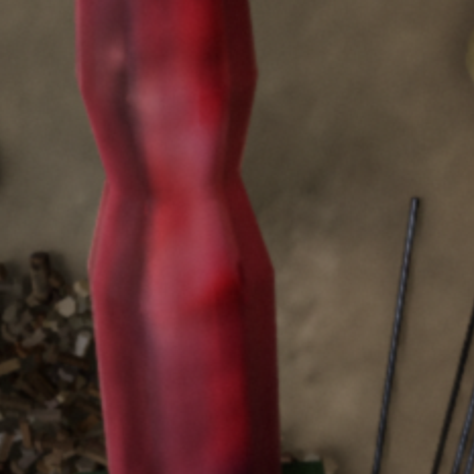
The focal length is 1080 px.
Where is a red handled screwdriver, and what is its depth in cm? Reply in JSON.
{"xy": [202, 399], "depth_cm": 13.0}
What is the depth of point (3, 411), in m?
0.314
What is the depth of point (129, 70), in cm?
11.7
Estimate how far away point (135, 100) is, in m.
0.117
